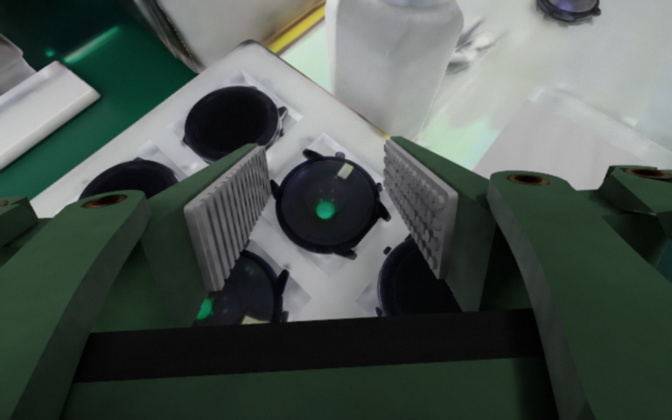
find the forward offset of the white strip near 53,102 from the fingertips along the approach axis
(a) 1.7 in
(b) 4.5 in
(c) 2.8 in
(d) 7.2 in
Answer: b
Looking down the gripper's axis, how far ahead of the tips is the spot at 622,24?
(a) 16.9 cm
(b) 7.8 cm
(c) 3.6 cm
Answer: a
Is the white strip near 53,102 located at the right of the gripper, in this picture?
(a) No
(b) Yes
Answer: a
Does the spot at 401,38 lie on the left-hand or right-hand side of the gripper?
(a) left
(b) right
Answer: b
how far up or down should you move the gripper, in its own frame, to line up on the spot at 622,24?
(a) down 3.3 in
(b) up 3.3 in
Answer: b
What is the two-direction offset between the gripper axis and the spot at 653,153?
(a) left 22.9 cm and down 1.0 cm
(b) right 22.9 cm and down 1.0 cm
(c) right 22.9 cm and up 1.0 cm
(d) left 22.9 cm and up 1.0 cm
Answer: b
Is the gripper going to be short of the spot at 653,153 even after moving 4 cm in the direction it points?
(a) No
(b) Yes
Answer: b
